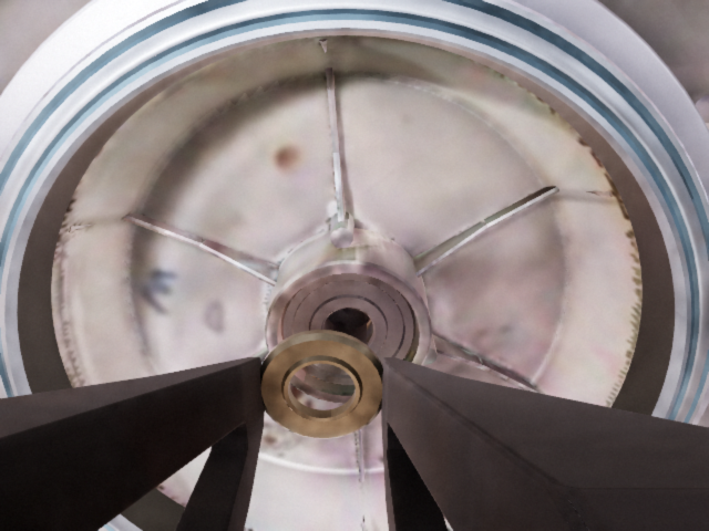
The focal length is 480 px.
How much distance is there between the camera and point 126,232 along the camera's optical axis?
4.52 inches

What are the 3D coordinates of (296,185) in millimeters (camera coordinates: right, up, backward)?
(-14, 19, -114)

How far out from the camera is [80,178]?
89 millimetres

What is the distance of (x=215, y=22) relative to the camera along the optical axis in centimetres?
6.7

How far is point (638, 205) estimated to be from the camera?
0.282ft

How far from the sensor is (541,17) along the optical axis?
0.224 feet

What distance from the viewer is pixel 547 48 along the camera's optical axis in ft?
0.227

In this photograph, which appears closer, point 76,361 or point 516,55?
point 516,55

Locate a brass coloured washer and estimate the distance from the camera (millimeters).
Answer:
(326, 350), 91 millimeters

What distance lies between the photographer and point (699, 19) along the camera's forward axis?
8.5cm

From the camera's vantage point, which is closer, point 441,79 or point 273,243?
point 441,79

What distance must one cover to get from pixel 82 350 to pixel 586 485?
0.116m

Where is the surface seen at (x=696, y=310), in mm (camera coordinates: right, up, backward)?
(62, -8, -87)

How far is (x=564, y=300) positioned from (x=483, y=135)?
0.048 metres

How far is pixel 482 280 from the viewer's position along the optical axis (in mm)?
125

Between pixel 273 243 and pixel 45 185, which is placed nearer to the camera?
pixel 45 185

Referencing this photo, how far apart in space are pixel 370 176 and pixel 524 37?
51 mm

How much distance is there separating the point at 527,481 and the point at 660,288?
0.085m
